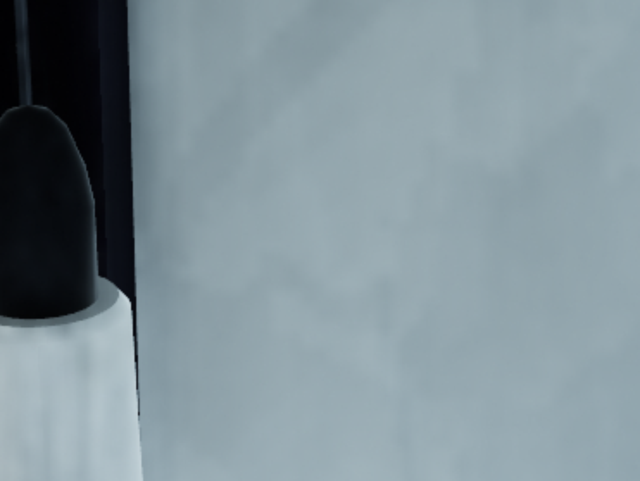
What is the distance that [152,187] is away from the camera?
0.116 meters

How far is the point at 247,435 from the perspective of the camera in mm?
115

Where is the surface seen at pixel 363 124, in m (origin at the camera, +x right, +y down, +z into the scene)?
(0.003, -0.007, 0.101)

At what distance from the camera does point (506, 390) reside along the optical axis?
0.098 metres

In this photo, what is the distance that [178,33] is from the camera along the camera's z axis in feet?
0.361

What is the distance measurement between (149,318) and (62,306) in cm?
6.8

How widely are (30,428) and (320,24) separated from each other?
2.15 inches

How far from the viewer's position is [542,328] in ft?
0.312

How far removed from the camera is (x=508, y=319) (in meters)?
0.097

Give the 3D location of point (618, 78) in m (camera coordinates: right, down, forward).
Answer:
(0.017, -0.009, 0.088)

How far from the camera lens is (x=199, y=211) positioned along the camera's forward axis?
0.113 meters

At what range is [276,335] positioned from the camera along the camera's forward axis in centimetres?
11.0

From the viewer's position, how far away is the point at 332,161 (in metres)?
0.103

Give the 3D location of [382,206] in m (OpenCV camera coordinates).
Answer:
(0.004, -0.002, 0.101)
